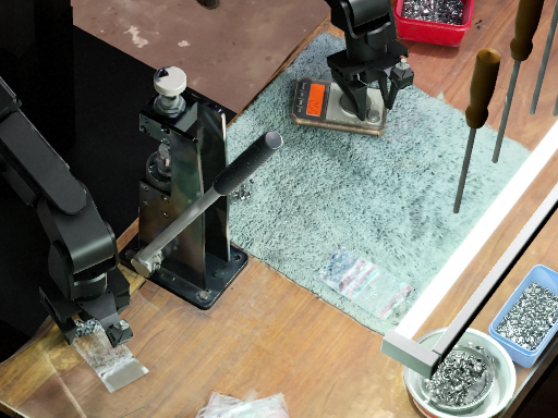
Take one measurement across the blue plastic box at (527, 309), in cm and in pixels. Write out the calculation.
Actual span ≈ 7.9 cm
Edges: (509, 297), (556, 330)
Span in pixels = √((556 − 509)² + (330 − 297)²) = 57 px
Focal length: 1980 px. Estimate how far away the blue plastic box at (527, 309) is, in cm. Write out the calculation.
Distance = focal length × actual span ÷ span in pixels = 1980 × 7.9 ÷ 57 = 274.4 cm
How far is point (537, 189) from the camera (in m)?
2.844
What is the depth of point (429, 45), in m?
3.013
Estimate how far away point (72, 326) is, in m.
2.544
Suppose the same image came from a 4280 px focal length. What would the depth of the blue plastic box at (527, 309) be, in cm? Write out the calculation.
Distance = focal length × actual span ÷ span in pixels = 4280 × 7.9 ÷ 57 = 593.2 cm
